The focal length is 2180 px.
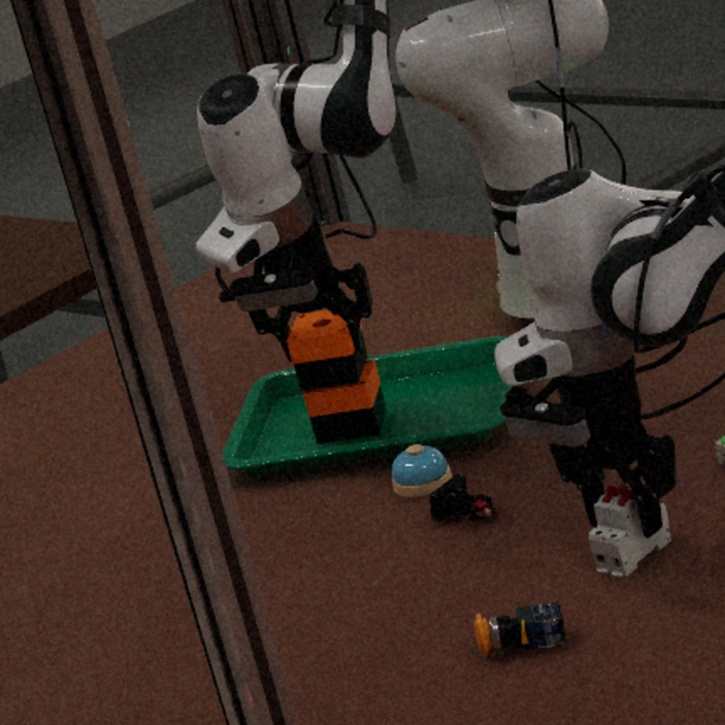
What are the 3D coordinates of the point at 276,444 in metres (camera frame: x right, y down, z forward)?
(-0.101, 0.097, 2.565)

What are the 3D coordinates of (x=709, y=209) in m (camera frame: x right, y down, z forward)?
(0.292, -0.129, 1.844)

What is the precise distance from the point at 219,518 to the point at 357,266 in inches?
32.83

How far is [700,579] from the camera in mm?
2059

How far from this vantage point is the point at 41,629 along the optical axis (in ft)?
7.47

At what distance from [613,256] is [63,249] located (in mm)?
1737

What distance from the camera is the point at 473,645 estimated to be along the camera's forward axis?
204.4cm

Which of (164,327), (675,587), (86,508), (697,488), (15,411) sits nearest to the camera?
(164,327)

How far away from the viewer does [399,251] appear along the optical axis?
3.10 metres

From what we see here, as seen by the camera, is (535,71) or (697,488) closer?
(697,488)

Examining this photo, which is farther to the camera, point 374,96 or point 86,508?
point 86,508

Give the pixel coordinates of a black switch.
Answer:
[446, 498]

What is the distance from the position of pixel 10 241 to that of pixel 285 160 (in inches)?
52.99

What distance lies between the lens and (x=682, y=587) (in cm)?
205.2

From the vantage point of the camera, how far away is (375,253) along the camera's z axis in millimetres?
3113

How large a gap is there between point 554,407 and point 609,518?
155mm

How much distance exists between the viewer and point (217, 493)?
1.64 meters

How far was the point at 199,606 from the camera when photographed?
1677 millimetres
